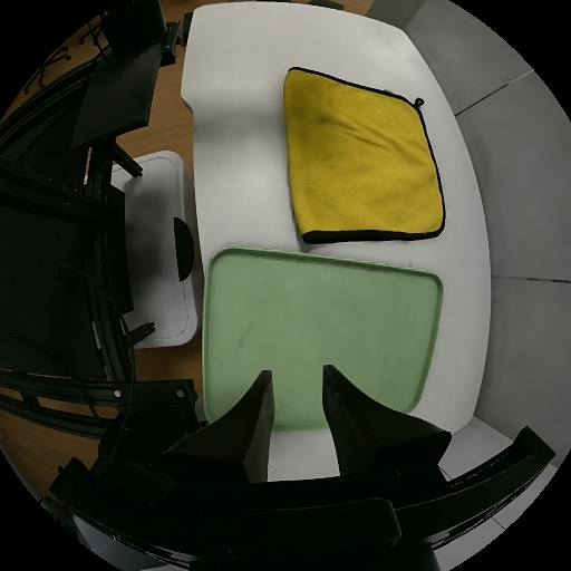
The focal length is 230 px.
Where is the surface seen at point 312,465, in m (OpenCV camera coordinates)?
(0.050, 0.331, 0.323)

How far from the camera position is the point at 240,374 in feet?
0.944

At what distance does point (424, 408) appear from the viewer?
35.4 cm

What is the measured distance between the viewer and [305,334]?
29.8 centimetres

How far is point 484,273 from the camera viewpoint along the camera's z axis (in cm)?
35.8

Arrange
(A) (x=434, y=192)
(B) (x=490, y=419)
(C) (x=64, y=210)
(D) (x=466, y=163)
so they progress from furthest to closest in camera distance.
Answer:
(B) (x=490, y=419)
(D) (x=466, y=163)
(A) (x=434, y=192)
(C) (x=64, y=210)

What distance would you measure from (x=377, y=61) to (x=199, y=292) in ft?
2.716

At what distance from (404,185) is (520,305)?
374 mm

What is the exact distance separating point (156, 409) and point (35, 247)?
33.2 cm

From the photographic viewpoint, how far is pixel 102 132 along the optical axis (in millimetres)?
175

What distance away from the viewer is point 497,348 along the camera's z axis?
0.364 metres

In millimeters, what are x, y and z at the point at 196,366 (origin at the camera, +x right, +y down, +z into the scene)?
(-437, 399, 1012)

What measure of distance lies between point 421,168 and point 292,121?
224 mm

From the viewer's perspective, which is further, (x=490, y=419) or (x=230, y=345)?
(x=490, y=419)

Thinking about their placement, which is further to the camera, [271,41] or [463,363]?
[463,363]

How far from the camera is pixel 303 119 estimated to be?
0.266 meters

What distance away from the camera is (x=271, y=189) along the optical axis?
28.0 centimetres
